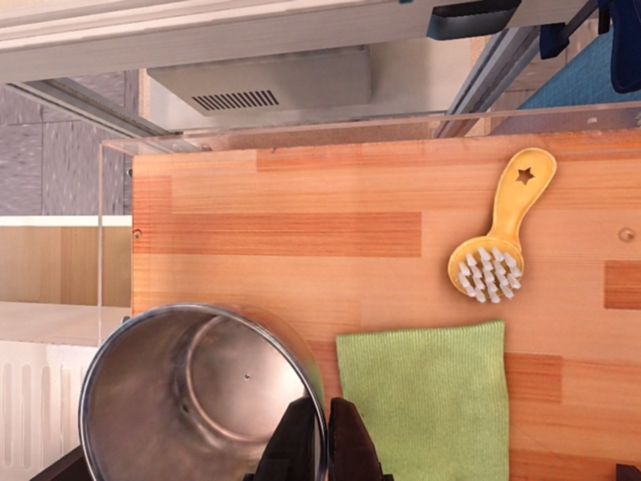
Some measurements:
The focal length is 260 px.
Between point (331, 428) and the yellow brush near (503, 269), the lens is nearest to point (331, 428).
Relative to the camera, point (548, 213) sits at a depth of 5.9 in.
Between point (498, 378) and point (59, 125), the object deeper in the scene is point (59, 125).
The distance from the camera to point (239, 258) is 7.5 in.
From point (515, 150) to the yellow brush near (503, 269) it is 3.2 in.
